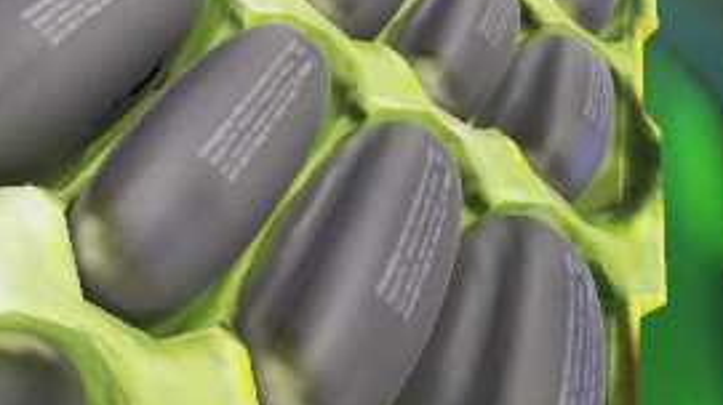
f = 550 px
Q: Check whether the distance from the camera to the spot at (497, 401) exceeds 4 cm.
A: yes
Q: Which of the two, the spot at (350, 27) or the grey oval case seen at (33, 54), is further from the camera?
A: spot at (350, 27)
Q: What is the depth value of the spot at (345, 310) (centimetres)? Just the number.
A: 7.8
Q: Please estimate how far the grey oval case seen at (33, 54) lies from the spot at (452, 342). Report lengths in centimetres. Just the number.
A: 7.7
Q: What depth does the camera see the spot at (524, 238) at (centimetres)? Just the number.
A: 11.0
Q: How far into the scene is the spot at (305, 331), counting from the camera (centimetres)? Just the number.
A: 7.6
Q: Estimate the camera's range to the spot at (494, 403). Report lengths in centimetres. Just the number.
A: 8.8
